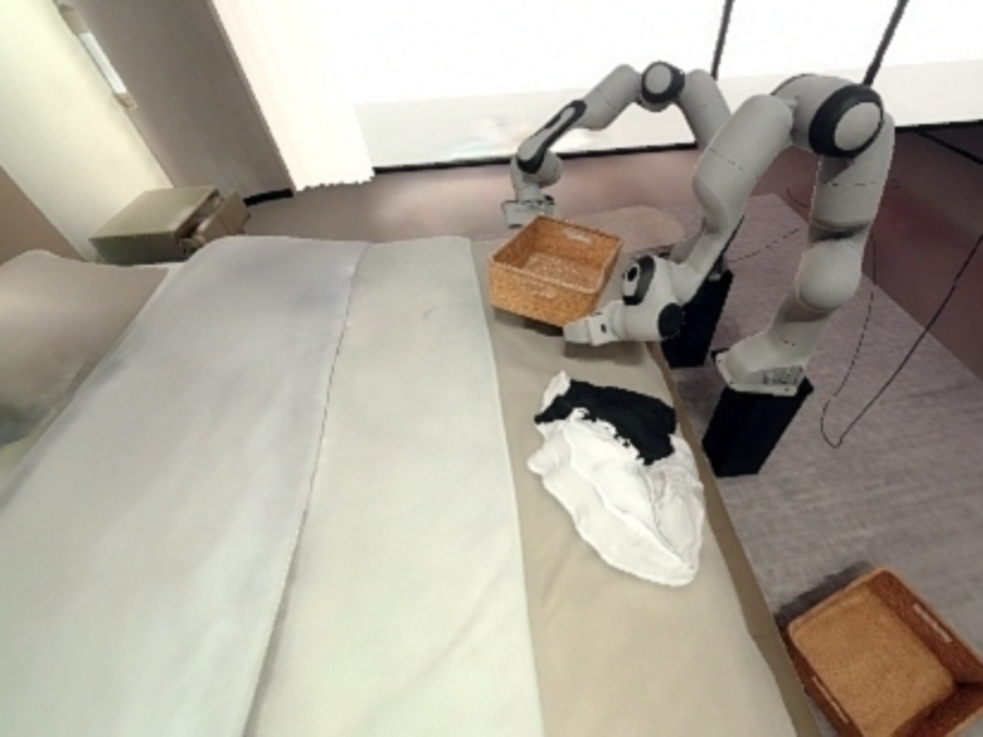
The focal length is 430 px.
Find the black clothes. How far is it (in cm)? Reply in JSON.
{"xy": [647, 435], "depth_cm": 95.7}
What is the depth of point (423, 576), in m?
0.799
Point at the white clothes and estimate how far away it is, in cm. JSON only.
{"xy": [604, 471], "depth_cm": 85.9}
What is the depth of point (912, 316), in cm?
198.3
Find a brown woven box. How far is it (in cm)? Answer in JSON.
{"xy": [549, 282], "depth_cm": 105.6}
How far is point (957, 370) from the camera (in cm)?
173.8
